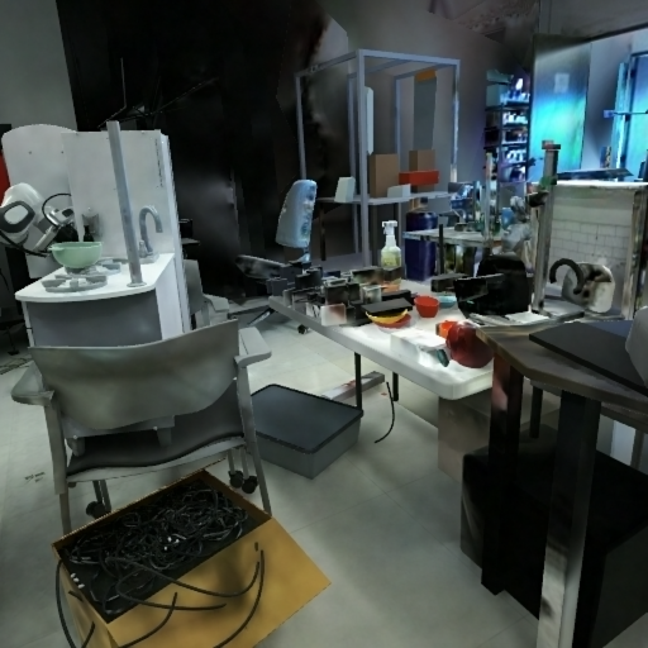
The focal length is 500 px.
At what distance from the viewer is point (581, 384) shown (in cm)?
87.4

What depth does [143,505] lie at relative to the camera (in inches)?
52.41

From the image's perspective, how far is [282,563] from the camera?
1128mm

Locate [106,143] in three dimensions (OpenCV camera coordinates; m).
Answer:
(-0.666, -0.553, 1.536)

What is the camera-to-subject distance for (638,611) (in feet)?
4.035

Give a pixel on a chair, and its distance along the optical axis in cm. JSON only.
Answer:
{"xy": [165, 382], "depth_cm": 120.0}

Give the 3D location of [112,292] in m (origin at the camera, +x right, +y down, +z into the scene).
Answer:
(-0.470, -0.069, 1.111)

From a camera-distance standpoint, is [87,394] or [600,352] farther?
[87,394]

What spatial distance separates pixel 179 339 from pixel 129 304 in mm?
182

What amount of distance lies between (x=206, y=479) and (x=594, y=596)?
3.260 ft

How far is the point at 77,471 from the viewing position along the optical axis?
1.219 m

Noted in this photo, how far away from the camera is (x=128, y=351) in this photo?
42.66 inches

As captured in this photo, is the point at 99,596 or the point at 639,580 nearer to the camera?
the point at 99,596

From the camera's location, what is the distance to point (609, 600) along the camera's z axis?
1.123m

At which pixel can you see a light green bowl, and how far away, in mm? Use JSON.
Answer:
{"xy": [81, 256], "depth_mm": 1265}

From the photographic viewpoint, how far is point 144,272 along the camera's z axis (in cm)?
132.9

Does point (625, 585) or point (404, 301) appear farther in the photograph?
point (404, 301)

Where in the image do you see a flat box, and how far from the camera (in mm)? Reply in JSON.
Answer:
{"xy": [286, 430], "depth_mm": 1980}

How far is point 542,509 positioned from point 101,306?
1142 millimetres

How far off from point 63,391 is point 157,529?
0.398 meters

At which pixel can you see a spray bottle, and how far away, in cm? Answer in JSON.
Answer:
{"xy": [395, 260], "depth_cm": 217.8}
